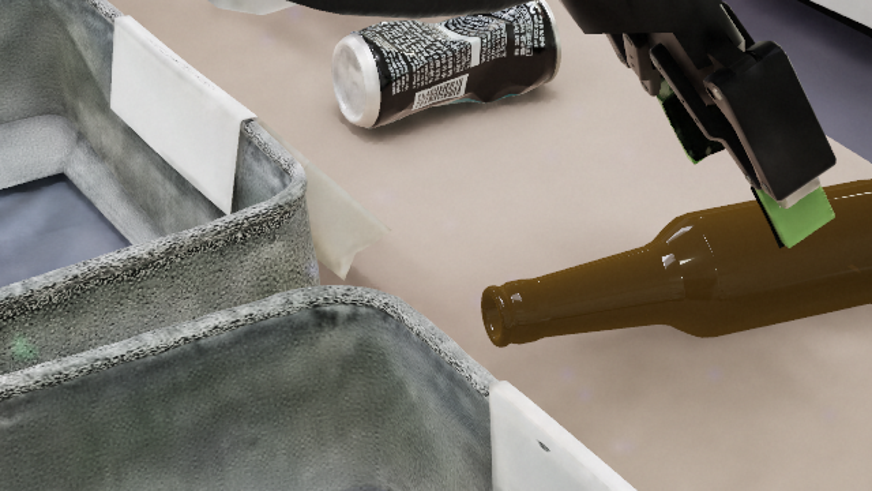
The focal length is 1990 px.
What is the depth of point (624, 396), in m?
0.810
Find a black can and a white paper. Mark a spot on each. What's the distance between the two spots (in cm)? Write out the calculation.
Black can: at (427, 62), depth ≈ 100.3 cm
White paper: at (342, 228), depth ≈ 84.6 cm
Difference in the image plane ≈ 9.2 cm
Depth difference = 100.3 − 84.6 = 15.7 cm
Distance = √(difference in the image plane² + depth difference²) = √(9.2² + 15.7²) = 18.2 cm
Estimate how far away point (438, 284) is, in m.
0.889
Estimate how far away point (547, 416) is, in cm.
61.0
